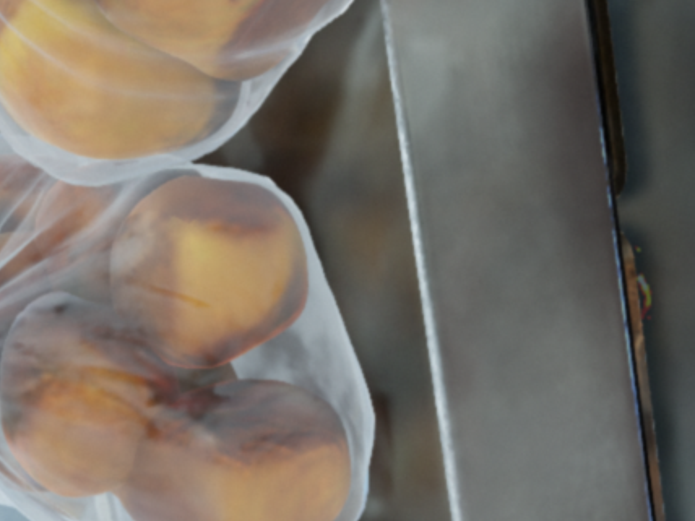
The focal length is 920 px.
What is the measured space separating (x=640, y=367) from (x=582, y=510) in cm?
52.4

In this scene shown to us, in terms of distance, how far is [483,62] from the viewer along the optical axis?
0.230 meters

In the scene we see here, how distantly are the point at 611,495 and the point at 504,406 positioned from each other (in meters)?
0.042

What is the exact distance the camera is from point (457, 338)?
0.229m

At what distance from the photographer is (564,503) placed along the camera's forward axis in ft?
0.787

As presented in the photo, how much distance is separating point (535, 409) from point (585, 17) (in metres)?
0.104

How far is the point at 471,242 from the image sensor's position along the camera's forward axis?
230mm

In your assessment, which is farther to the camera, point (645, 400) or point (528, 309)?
point (645, 400)

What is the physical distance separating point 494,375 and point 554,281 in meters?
0.029

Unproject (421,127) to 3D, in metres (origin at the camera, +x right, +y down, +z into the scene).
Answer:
(0.018, -0.033, 0.225)

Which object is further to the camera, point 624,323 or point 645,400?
point 645,400

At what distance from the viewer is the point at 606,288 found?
24.3cm

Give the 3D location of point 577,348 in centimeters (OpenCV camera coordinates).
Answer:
(6.0, 2.3, 24.0)

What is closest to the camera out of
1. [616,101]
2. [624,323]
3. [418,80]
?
[418,80]

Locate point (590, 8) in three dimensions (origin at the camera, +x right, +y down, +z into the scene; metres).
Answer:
(0.064, -0.067, 0.242)

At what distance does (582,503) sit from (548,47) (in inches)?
4.72

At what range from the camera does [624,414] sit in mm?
245

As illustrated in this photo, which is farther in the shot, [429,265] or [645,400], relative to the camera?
[645,400]

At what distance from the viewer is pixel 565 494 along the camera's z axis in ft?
0.787

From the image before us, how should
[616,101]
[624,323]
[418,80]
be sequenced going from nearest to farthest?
[418,80], [624,323], [616,101]

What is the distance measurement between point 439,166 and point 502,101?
2.5 cm

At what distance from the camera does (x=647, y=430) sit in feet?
2.425

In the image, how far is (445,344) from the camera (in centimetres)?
22.8
